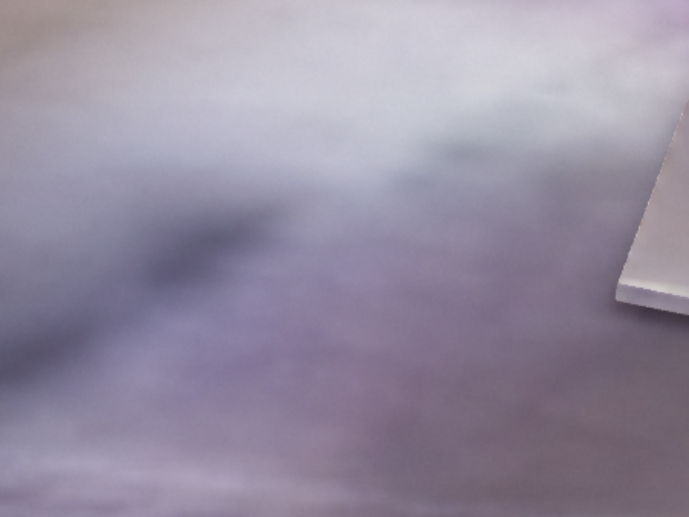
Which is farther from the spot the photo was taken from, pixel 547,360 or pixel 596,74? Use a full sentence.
Depth comparison of pixel 547,360 and pixel 596,74: the farther is pixel 596,74.

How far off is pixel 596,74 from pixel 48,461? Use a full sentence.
Measured point to point, pixel 48,461 and pixel 596,74 are 12.9cm apart.

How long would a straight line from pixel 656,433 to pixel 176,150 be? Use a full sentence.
The Euclidean distance from pixel 656,433 to pixel 176,150 measures 8.8cm.

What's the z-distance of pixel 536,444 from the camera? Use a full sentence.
The photo places pixel 536,444 at a depth of 35.6cm.

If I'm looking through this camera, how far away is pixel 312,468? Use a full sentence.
The z-distance from the camera to pixel 312,468 is 34.8cm.

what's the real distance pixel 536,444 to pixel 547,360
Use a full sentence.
The direct distance between pixel 536,444 and pixel 547,360 works out to 1.9cm.

